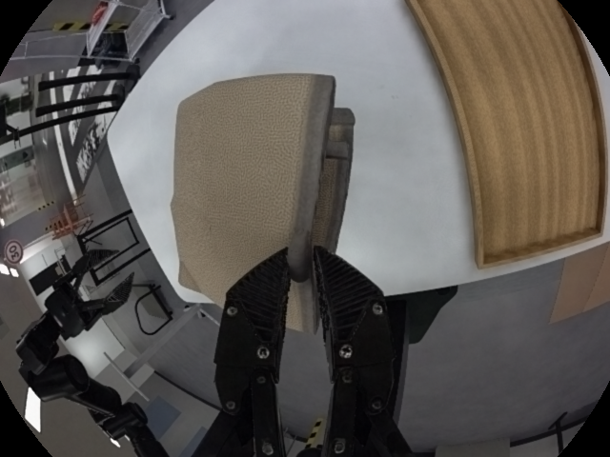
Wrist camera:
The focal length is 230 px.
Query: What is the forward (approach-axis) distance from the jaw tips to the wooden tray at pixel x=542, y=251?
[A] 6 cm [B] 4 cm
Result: B
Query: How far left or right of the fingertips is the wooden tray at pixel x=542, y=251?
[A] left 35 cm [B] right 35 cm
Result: B
